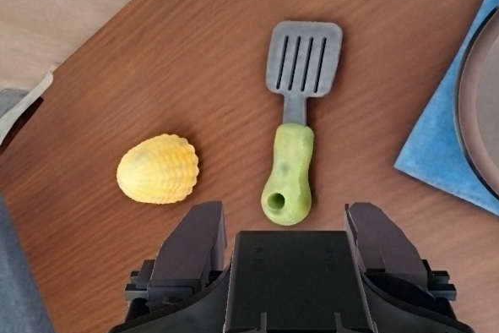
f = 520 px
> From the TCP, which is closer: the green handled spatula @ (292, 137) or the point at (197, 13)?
green handled spatula @ (292, 137)
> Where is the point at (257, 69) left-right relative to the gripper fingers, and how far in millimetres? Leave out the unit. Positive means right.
-12
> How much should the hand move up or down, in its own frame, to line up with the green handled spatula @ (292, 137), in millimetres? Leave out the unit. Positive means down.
-18
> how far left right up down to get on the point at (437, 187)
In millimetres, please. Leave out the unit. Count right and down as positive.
(63, -7)
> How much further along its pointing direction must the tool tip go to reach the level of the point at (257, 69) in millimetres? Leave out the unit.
76
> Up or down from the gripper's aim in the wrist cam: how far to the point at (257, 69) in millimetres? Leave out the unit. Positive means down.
-39
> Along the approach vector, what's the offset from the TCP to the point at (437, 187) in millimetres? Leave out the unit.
16
